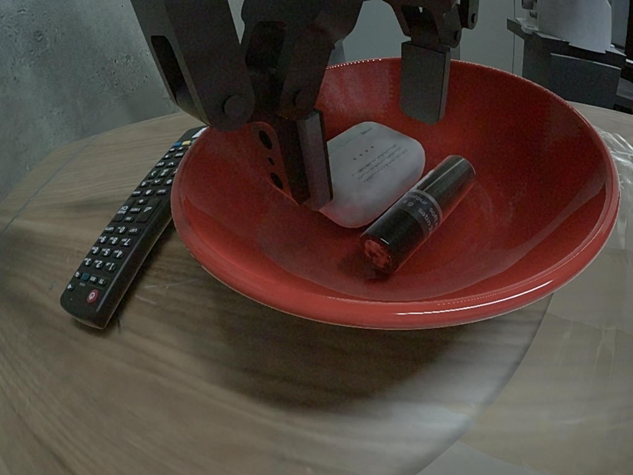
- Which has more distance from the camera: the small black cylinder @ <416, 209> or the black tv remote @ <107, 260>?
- the black tv remote
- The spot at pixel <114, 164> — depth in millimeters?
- about 290 millimeters
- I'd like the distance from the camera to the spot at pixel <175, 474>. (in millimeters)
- about 80 millimeters
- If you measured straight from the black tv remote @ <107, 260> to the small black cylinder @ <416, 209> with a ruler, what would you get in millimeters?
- about 155 millimeters
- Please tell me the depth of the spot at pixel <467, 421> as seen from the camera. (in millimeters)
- about 79 millimeters
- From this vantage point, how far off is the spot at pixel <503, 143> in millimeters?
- about 130 millimeters
